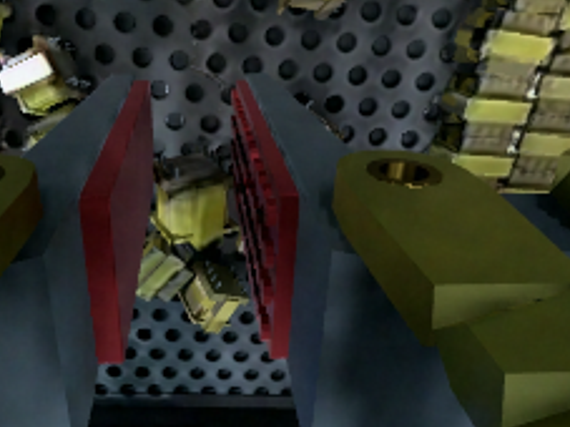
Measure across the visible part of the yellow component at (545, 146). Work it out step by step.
Actual size: about 1.6 cm
Edges: (544, 170), (548, 115)
Size in pixels = sqrt((548 - 544)^2 + (170 - 115)^2) = 55 px
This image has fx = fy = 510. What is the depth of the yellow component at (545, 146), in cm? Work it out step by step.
Distance from the camera = focal length * actual size / size in pixels = 510 * 1.6 / 55 = 14.8 cm
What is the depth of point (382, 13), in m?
0.137
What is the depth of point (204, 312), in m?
0.155
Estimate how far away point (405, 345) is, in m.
0.042
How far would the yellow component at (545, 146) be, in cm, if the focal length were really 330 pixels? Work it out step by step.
Distance from the camera = focal length * actual size / size in pixels = 330 * 1.6 / 55 = 9.6 cm
